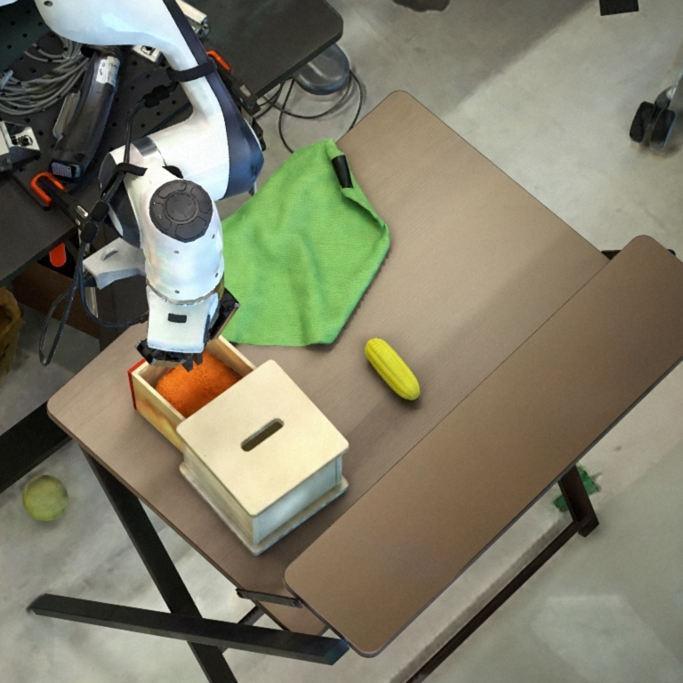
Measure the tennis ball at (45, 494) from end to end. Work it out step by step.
Real size: about 6.4 cm
Edge pixels: (45, 474), (45, 520)
Apparent size = 520 - 474 = 46 px
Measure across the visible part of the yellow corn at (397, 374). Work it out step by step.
Real size: about 9.4 cm
Edge pixels: (368, 340), (417, 397)
Apparent size = sqrt((417 - 368)^2 + (397 - 340)^2) = 75 px
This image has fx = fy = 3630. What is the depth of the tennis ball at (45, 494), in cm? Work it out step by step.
Distance from the camera = focal length * real size / apparent size = 3630 * 6.4 / 46 = 505.0 cm
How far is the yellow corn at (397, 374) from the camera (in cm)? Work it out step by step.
Distance from the camera = focal length * real size / apparent size = 3630 * 9.4 / 75 = 455.0 cm
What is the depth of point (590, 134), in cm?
536.9
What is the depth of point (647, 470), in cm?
512.4
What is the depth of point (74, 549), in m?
5.09
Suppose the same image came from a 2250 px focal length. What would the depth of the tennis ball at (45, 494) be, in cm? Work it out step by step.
Distance from the camera = focal length * real size / apparent size = 2250 * 6.4 / 46 = 313.0 cm
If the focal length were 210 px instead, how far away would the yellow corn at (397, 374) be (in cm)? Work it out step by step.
Distance from the camera = focal length * real size / apparent size = 210 * 9.4 / 75 = 26.3 cm
